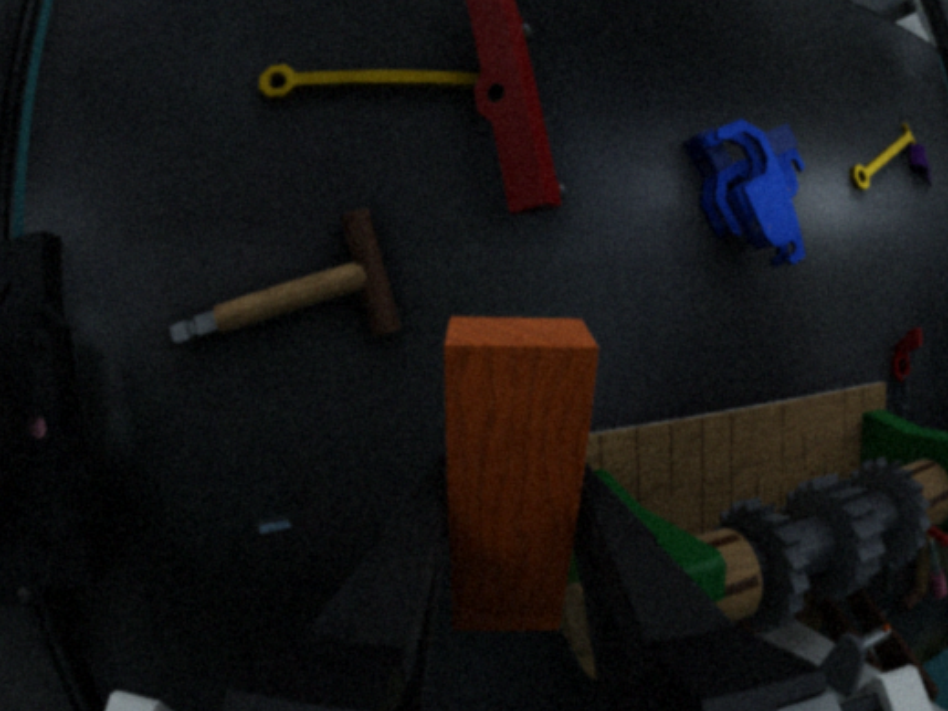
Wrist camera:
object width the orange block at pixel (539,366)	3.0 cm
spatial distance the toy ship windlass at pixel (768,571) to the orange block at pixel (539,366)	17.7 cm
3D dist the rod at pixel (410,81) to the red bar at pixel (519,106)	6.5 cm
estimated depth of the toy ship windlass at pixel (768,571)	20.6 cm
